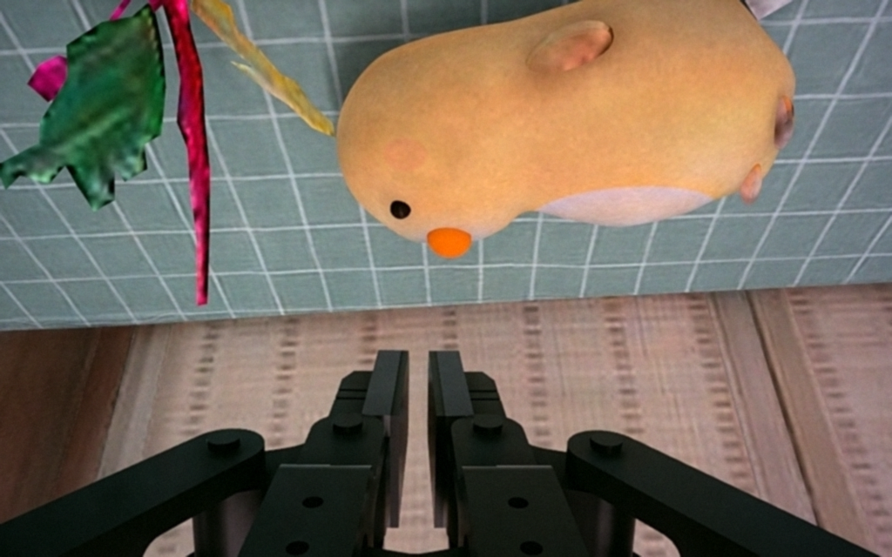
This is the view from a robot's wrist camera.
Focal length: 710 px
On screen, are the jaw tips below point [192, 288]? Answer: Yes.
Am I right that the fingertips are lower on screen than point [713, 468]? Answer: No.
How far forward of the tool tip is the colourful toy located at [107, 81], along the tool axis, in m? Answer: 0.142 metres.
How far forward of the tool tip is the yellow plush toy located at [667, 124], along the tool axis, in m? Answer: 0.146 metres.
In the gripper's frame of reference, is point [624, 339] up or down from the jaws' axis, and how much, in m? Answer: 0.112 metres down.
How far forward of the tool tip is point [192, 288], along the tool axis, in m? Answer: 0.366 metres.
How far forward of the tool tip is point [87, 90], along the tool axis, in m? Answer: 0.138 metres.
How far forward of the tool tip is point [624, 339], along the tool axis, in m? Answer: 0.363 metres.
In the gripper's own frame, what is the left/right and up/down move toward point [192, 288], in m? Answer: 0.170 metres to the left, 0.069 metres down.
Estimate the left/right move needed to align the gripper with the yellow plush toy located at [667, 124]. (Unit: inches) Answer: 3.9 inches to the right.
